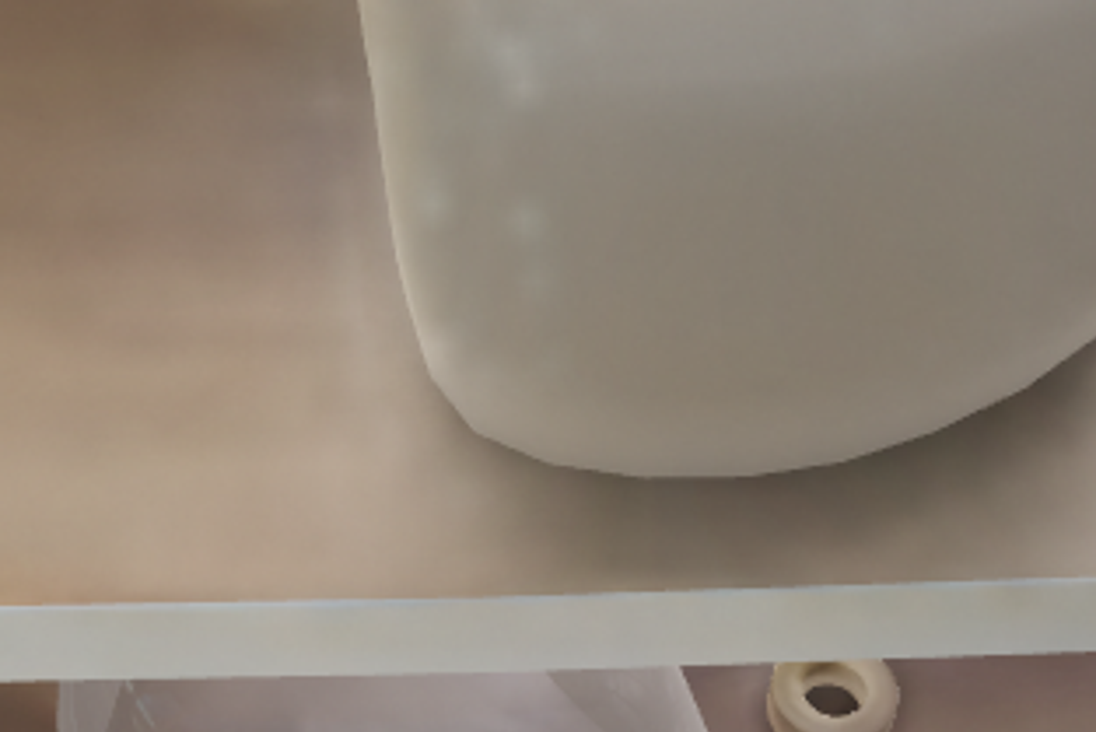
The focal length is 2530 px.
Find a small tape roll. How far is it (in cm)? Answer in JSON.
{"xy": [873, 688], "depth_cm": 104.5}
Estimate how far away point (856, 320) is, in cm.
70.1
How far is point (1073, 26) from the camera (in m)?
0.688
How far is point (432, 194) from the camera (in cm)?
71.3
